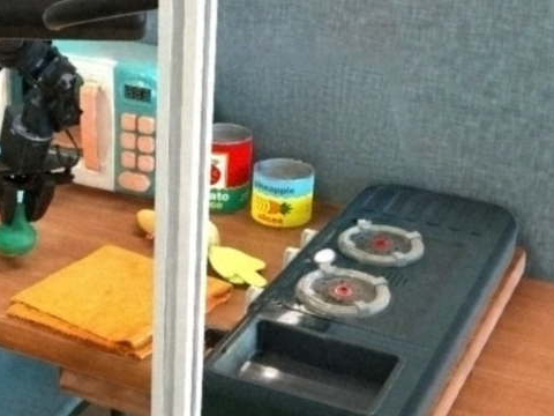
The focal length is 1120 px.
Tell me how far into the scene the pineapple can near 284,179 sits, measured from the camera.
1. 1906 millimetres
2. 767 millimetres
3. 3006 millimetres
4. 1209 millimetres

4

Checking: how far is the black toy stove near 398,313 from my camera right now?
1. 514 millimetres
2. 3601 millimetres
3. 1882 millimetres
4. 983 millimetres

4

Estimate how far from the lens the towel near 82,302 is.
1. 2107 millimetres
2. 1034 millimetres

2

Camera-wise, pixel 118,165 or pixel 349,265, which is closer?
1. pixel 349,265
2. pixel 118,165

1

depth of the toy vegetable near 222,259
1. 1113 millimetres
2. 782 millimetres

1

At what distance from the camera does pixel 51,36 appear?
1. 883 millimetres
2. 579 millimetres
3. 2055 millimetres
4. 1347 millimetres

2

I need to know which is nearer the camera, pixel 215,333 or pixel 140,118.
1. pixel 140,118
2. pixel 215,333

2

